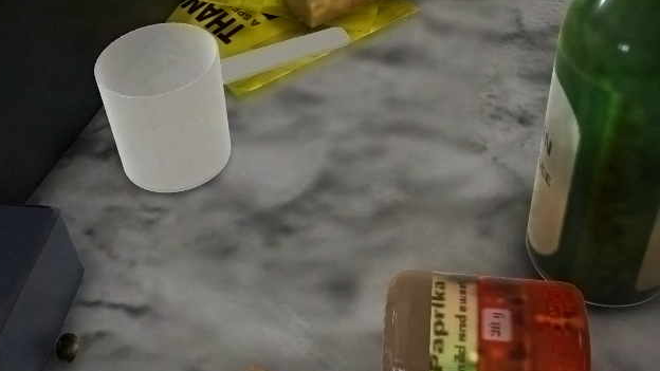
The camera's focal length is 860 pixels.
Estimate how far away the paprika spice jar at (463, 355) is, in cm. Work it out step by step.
Actual size ~ 4.2 cm
Edge pixels: (383, 349), (550, 363)
Size in the image = sqrt((550 - 383)**2 + (363 - 349)**2) = 168 px
Distance from the camera = focal length * actual size / size in the image = 860 * 4.2 / 168 = 21.5 cm
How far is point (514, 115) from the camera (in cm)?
35.1
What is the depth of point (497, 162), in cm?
33.2
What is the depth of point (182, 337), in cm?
28.7
